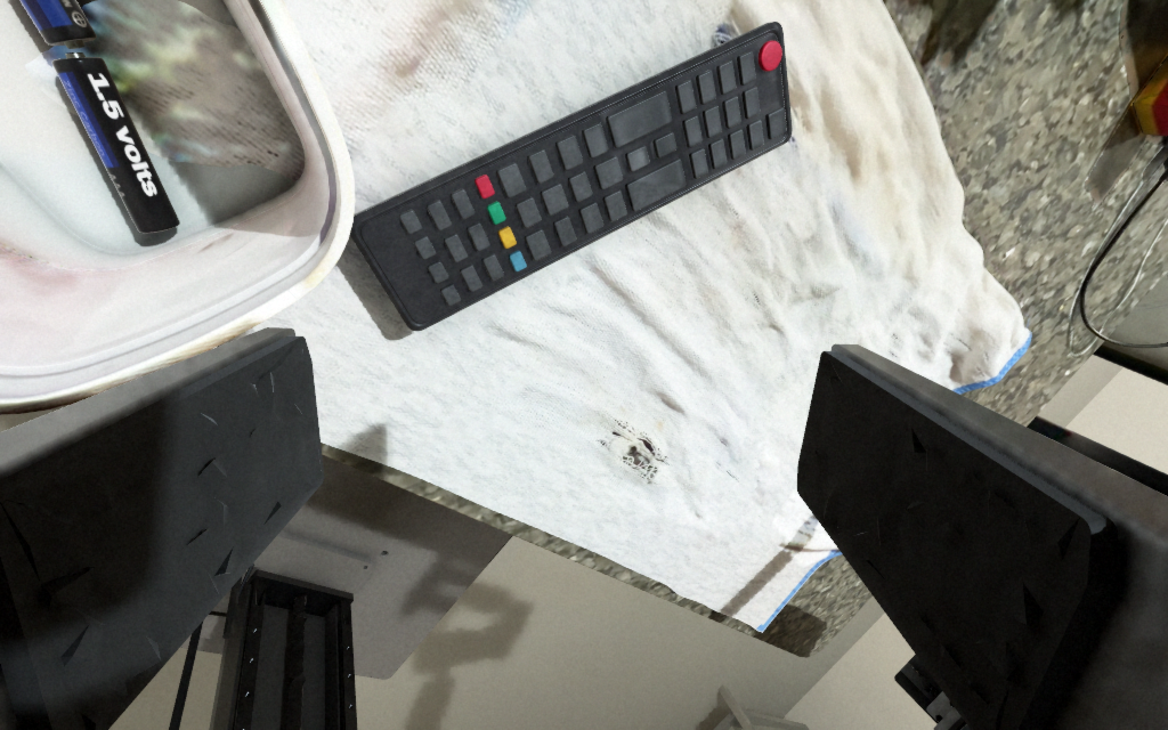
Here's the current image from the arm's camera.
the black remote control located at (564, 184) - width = 4.4 cm
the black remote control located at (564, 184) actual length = 16.7 cm
